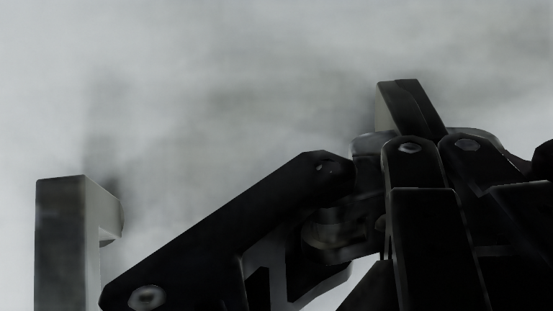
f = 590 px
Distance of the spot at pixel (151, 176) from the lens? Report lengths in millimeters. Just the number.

172

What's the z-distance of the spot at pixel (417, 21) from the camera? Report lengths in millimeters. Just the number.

183

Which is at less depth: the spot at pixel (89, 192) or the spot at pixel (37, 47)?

spot at pixel (89, 192)

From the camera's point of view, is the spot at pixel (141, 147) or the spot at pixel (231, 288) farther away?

spot at pixel (141, 147)

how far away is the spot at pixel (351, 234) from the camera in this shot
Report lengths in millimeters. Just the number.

125

